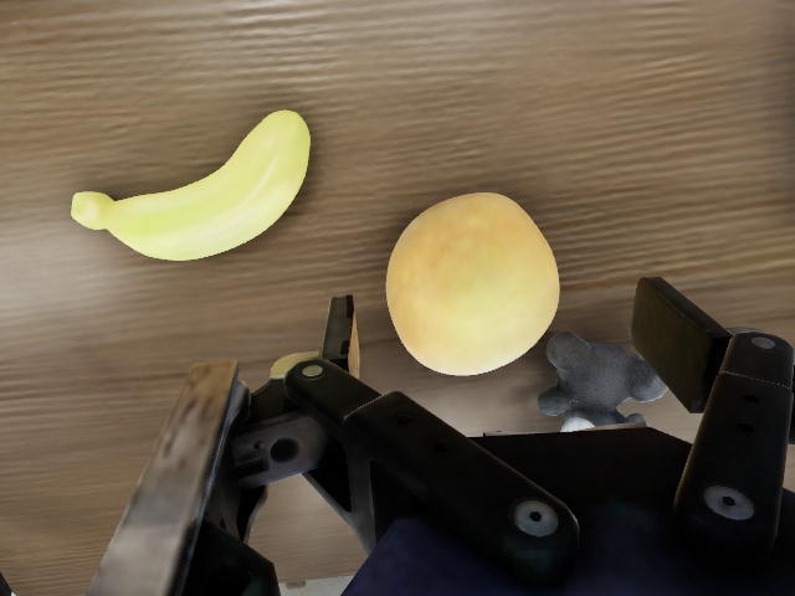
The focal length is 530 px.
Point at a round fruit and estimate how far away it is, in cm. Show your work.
Location: (498, 287)
Opposite edges: (393, 323), (548, 245)
Span in the image = sqrt((548 - 393)^2 + (323 - 245)^2) = 174 px
Actual span ≈ 6.1 cm
Depth = focal length * actual span / span in the image = 530 * 6.1 / 174 = 18.6 cm
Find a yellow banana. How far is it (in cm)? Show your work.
Location: (281, 160)
Opposite edges: (115, 236), (307, 158)
Span in the image = sqrt((307 - 115)^2 + (236 - 158)^2) = 207 px
Actual span ≈ 7.7 cm
Depth = focal length * actual span / span in the image = 530 * 7.7 / 207 = 19.7 cm
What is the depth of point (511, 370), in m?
0.257
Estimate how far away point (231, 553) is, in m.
0.072
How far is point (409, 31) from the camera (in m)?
0.196
